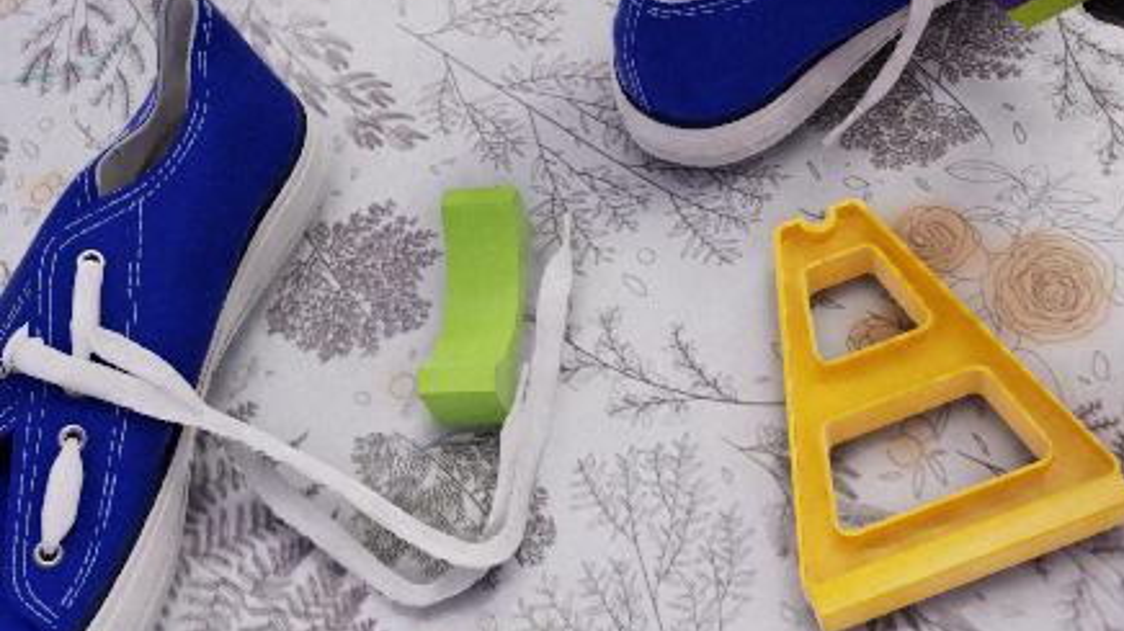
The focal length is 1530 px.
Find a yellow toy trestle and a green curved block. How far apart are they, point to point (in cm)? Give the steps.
Yellow toy trestle: at (841, 400), depth ≈ 46.6 cm
Green curved block: at (475, 235), depth ≈ 50.7 cm
Gap in the image plane ≈ 12.7 cm
Depth gap = 50.7 - 46.6 = 4.1 cm
Straight-line distance = √(gap in the image plane² + depth gap²) = √(12.7² + 4.1²) = 13.3 cm
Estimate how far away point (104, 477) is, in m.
0.457
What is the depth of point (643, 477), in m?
0.474
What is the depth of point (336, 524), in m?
0.477
